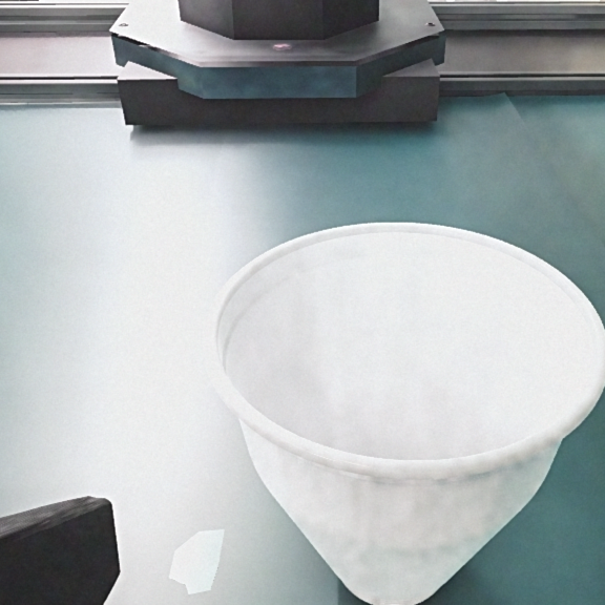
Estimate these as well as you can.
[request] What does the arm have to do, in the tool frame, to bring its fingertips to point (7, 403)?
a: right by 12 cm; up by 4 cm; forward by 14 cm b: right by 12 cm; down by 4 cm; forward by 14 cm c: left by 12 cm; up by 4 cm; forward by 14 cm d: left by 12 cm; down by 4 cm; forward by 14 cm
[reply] d: left by 12 cm; down by 4 cm; forward by 14 cm
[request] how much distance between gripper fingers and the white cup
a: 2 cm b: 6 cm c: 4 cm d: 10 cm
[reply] d: 10 cm
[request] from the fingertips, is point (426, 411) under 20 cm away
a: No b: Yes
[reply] b: Yes
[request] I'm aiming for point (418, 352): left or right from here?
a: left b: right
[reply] b: right
